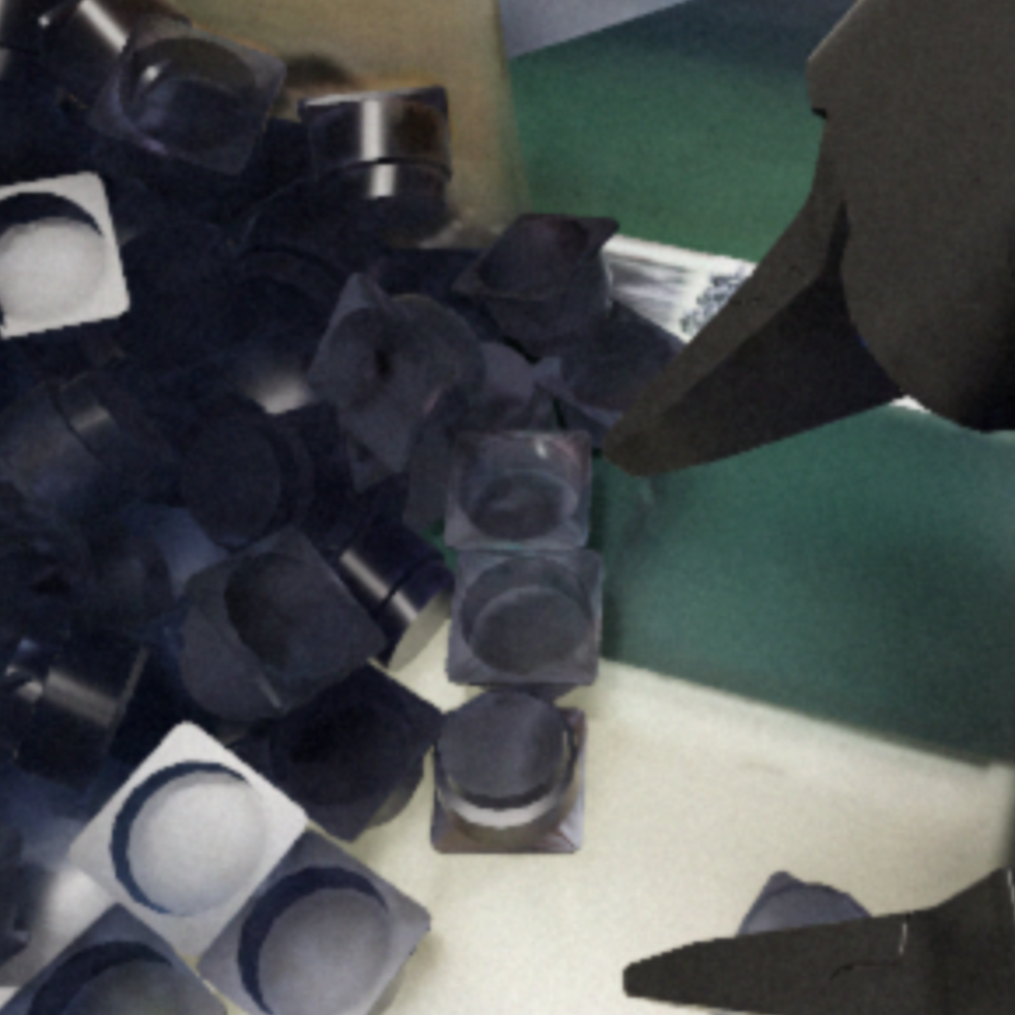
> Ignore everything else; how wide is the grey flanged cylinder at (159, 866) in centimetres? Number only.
4.4
